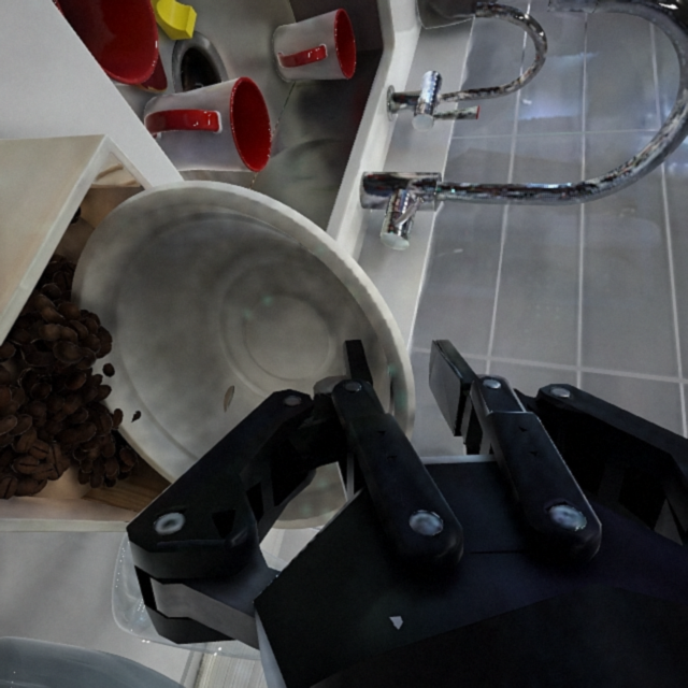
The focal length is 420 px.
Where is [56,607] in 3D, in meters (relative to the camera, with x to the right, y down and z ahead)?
(-0.150, 0.138, 0.217)

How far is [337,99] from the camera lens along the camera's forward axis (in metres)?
0.678

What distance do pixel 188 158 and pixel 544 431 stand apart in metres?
0.469

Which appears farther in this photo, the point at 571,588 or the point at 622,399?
the point at 622,399

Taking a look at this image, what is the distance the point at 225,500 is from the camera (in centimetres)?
8.3

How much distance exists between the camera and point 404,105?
0.686 meters

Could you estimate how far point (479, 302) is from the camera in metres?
0.570

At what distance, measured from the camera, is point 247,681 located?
335mm

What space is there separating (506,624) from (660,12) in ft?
1.766

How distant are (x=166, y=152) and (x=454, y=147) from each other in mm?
477

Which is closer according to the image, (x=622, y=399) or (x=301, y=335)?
(x=301, y=335)

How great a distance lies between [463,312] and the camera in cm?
56.9

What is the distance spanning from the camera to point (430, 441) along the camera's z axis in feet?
1.657

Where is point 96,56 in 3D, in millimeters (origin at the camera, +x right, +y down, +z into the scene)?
(-190, -221, 319)

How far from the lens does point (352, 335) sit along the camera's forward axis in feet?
0.674

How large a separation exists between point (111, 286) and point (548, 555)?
18.5 centimetres

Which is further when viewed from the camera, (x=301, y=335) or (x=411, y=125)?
(x=411, y=125)
